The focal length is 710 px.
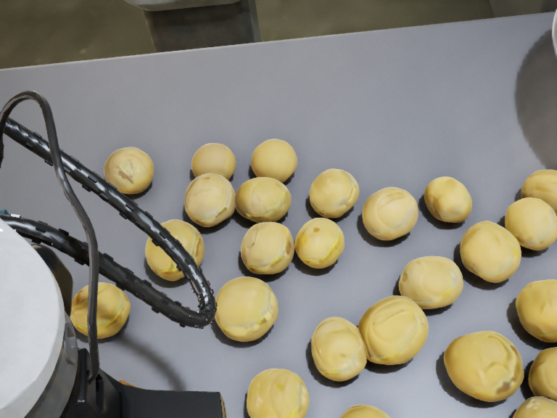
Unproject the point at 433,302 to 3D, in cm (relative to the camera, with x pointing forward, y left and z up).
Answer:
(40.3, -8.8, -5.3)

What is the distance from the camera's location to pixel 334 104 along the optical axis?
520 millimetres

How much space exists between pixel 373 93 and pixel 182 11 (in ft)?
0.74

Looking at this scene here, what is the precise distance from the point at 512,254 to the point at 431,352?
0.237 ft

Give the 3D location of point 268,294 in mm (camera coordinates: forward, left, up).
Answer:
(407, 6, -49)

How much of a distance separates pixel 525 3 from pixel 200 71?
4.303 ft

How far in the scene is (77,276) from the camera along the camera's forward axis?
45.7cm

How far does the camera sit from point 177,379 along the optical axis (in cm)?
41.2

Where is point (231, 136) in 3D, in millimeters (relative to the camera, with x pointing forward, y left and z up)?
(512, 34, 52)

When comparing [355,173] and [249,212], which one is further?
[355,173]

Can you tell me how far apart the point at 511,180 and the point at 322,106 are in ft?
0.47

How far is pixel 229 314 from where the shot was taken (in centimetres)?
39.9

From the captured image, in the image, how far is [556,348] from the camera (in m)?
0.37

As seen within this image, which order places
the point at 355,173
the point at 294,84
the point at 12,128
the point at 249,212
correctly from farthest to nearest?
the point at 294,84, the point at 355,173, the point at 249,212, the point at 12,128

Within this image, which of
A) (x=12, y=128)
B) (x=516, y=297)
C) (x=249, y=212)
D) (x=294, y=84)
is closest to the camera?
(x=12, y=128)

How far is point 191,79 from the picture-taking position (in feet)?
1.80

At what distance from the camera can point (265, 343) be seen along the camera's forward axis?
0.42m

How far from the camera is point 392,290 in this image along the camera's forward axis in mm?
430

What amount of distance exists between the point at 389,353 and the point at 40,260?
218 millimetres

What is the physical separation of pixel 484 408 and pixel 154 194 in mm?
252

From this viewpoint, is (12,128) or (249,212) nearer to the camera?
(12,128)

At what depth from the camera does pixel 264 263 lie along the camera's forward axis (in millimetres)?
423

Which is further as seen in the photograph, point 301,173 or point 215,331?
point 301,173
